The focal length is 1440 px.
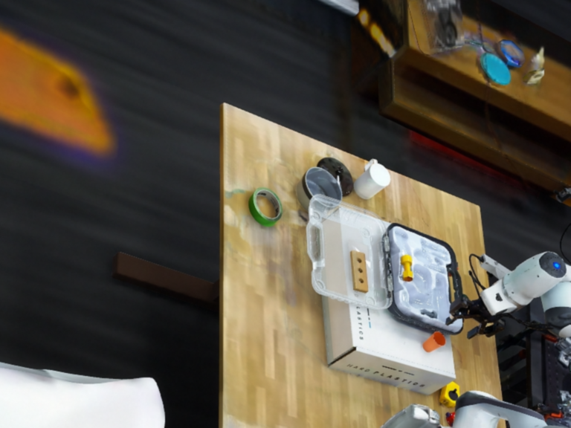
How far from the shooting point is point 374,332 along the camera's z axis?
3605 mm

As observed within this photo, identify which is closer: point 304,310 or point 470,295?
point 304,310

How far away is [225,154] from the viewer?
12.386ft

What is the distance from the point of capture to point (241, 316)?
352.3cm

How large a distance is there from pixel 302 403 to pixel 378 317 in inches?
12.28

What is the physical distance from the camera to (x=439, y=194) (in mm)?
4222

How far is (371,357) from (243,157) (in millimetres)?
645

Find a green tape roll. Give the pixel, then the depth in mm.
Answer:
(272, 222), 3721 mm

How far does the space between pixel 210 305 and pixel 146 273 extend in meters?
0.24

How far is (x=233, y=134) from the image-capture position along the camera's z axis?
3.83 meters

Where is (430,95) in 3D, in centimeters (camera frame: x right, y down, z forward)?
(54.4, -44.6, 541.2)

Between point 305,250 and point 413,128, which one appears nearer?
point 305,250

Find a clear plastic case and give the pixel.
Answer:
(336, 246)

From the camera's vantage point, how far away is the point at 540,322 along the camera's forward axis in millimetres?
4083

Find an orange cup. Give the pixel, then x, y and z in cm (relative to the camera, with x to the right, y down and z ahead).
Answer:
(433, 345), at (37.5, 33.3, 365.2)

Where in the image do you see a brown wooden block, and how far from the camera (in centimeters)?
(357, 277), 364.5 centimeters

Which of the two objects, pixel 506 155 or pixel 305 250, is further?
pixel 506 155

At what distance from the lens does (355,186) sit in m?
4.00

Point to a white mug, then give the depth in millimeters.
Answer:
(377, 180), 3956 millimeters

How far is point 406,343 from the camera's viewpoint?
365.3 centimetres

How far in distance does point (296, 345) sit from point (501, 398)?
689mm

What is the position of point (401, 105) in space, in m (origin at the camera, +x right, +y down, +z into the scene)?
(0.416, -0.389, 5.172)
